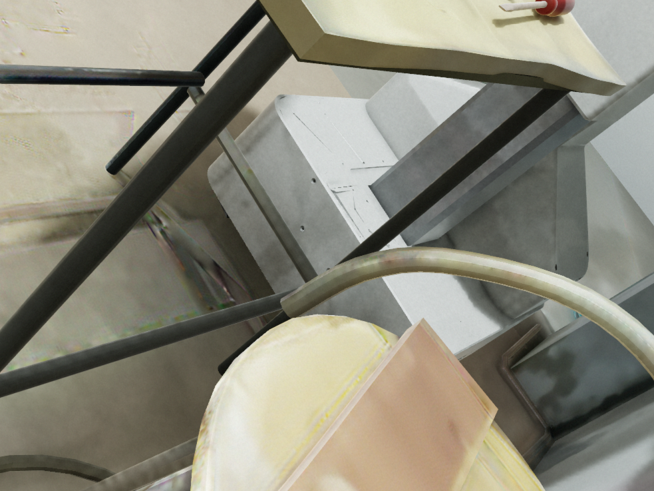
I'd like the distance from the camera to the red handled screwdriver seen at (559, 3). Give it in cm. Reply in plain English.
Close to 78.3 centimetres.

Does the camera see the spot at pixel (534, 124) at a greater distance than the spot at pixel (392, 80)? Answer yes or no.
No

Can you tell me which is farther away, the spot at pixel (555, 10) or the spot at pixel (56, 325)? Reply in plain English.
The farther one is the spot at pixel (56, 325).

